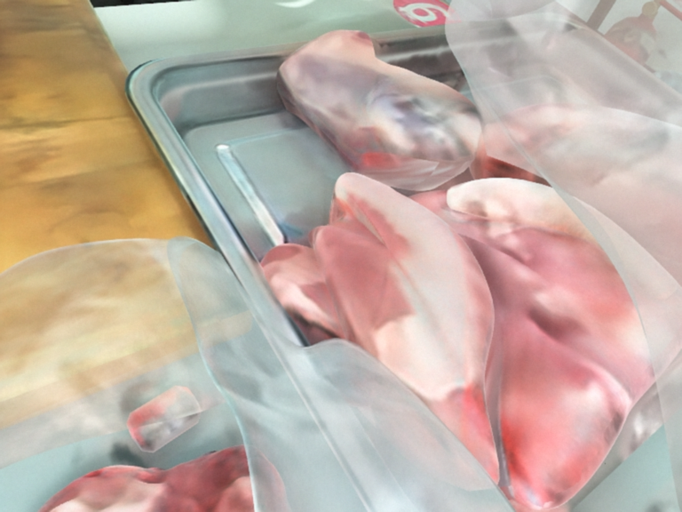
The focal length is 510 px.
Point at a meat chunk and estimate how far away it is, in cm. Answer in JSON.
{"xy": [394, 143], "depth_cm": 29.4}
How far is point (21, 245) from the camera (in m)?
0.216
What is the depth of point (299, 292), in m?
0.216
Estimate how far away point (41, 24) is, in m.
0.314
